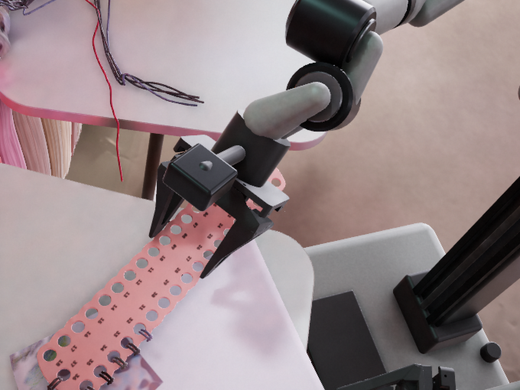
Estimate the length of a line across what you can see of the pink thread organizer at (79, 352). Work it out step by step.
Actual size: about 5.9 cm
Edges: (114, 276), (160, 323)
Size in pixels = sqrt((160 - 114)^2 + (323 - 276)^2) = 66 px
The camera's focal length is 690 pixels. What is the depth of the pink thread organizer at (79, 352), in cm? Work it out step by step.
Distance = focal length * actual size / size in pixels = 690 * 5.9 / 66 = 61.7 cm
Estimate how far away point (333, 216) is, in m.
1.865
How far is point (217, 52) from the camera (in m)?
0.840
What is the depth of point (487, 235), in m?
1.238
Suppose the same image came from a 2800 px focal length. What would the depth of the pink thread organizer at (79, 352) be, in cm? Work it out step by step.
Distance = focal length * actual size / size in pixels = 2800 * 5.9 / 66 = 250.3 cm
